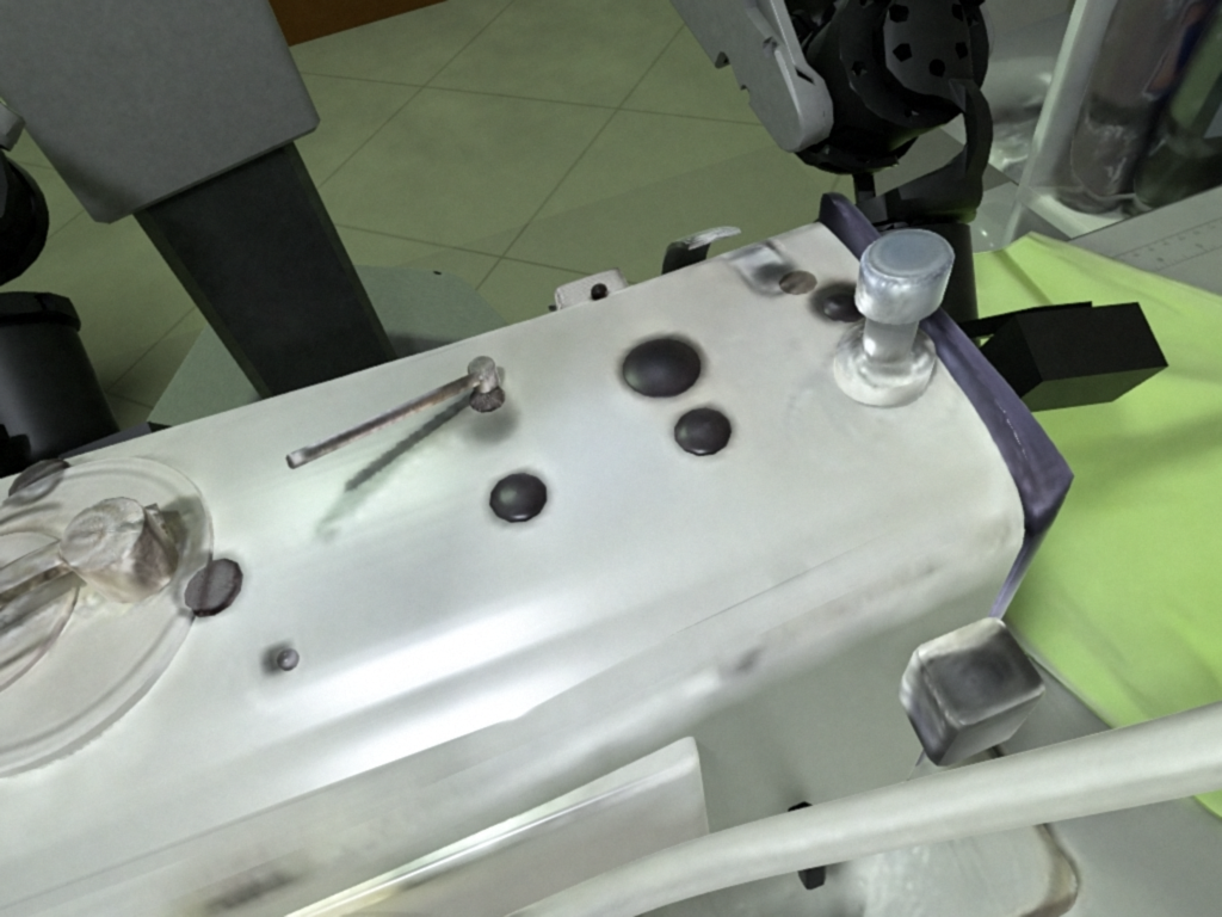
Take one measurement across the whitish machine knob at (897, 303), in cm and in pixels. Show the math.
Real size ≈ 2.9 cm
Edge pixels: (873, 404), (916, 229)
Size in pixels = √((916 − 873)² + (404 − 229)²) = 180 px
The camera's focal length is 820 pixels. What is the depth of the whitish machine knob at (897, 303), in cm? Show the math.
Depth = focal length × real size ÷ size in pixels = 820 × 2.9 ÷ 180 = 13.2 cm
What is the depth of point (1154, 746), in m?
0.08
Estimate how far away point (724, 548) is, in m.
0.14
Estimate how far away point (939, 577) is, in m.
0.14
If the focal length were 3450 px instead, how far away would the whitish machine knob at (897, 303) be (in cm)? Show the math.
Depth = focal length × real size ÷ size in pixels = 3450 × 2.9 ÷ 180 = 55.6 cm
